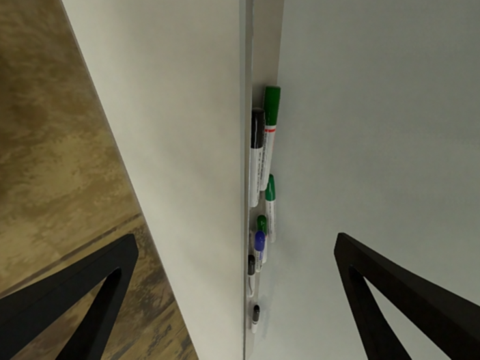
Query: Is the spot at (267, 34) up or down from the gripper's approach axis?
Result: Up
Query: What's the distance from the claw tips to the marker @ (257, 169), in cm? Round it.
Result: 16 cm
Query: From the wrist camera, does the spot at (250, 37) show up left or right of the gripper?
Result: Right
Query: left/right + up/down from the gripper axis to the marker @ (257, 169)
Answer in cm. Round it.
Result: 2 cm to the right, then 4 cm down
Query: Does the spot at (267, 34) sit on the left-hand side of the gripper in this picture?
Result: No
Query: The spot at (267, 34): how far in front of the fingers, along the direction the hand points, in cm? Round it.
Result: 16 cm
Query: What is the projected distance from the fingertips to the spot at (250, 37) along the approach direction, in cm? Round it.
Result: 13 cm
